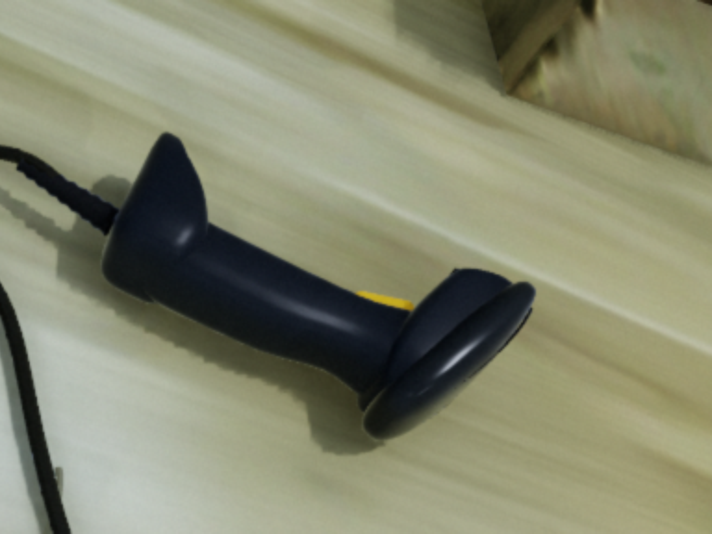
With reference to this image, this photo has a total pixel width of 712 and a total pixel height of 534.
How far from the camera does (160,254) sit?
40.3cm

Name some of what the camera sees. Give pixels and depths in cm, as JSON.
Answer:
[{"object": "black scanner cable", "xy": [58, 521], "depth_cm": 35.3}, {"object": "dark barcode scanner", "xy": [201, 267], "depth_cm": 40.8}]

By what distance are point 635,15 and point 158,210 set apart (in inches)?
13.31

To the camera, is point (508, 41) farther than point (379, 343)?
Yes

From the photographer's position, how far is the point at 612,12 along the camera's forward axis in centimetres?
61.9

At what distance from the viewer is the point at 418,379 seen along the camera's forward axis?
411mm

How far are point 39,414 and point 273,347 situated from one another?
0.304ft

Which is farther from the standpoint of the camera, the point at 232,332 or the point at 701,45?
the point at 701,45

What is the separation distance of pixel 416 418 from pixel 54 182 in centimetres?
16.5

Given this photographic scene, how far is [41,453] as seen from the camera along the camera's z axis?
36.3 cm

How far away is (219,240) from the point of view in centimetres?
41.7

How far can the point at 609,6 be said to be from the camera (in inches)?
24.25

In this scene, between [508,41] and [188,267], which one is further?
[508,41]

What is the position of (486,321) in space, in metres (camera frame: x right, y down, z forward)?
(0.051, 0.021, 0.431)

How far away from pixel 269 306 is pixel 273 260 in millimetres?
21

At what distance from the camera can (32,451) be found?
0.364m

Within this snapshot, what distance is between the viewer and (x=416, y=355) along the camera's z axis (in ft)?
1.371

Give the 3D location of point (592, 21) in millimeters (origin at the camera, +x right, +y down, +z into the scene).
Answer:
(133, -138, 623)
